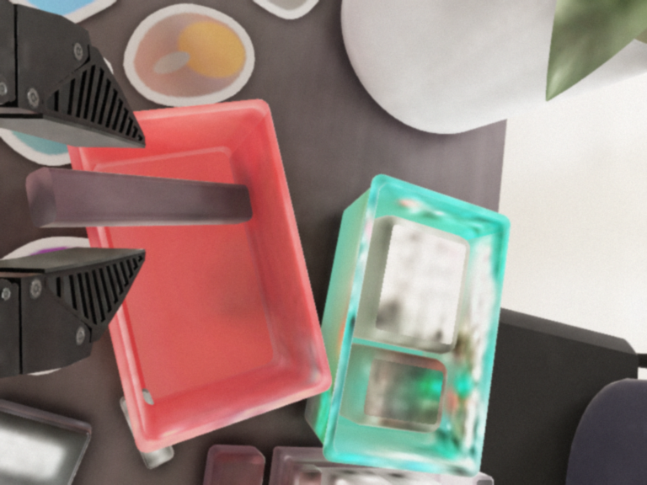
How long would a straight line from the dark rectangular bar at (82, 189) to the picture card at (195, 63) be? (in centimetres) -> 13.0 cm
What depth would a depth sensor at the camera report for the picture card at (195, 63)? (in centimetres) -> 30.0 cm
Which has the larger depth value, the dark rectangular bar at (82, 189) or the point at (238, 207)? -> the point at (238, 207)
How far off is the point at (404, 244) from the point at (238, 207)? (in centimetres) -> 9.3 cm
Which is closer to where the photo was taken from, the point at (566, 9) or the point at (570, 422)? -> the point at (566, 9)
